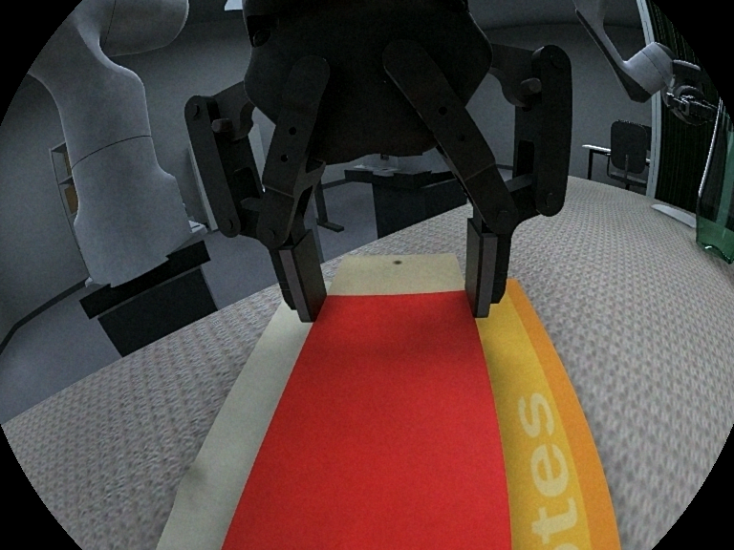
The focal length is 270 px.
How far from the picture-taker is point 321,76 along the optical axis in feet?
0.199

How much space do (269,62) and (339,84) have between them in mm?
26

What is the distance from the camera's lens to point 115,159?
0.171 meters

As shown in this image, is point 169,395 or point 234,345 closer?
point 169,395

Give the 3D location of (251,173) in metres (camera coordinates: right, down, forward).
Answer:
(-0.049, -0.044, 0.104)

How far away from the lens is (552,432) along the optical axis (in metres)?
0.069

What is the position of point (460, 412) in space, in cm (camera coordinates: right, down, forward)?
(2.7, 4.0, 7.0)

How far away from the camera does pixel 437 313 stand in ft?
0.364

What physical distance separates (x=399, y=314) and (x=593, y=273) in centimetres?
16.9

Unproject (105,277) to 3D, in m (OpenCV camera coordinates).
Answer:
(-0.281, 0.003, 0.197)

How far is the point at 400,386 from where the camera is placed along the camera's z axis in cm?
8.3

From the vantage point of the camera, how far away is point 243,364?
130 mm

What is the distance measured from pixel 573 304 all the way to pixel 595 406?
7.7 centimetres

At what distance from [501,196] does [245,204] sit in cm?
9.5

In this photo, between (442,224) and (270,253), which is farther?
(442,224)

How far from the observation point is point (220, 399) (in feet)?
0.359

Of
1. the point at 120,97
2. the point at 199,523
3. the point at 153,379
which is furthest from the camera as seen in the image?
the point at 120,97

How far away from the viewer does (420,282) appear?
0.134m

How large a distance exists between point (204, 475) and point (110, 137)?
0.299 m

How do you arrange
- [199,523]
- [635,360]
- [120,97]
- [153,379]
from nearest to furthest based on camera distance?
[199,523] < [635,360] < [153,379] < [120,97]

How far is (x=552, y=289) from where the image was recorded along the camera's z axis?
153mm

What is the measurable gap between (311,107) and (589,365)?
157 mm

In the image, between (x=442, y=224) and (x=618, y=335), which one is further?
(x=442, y=224)
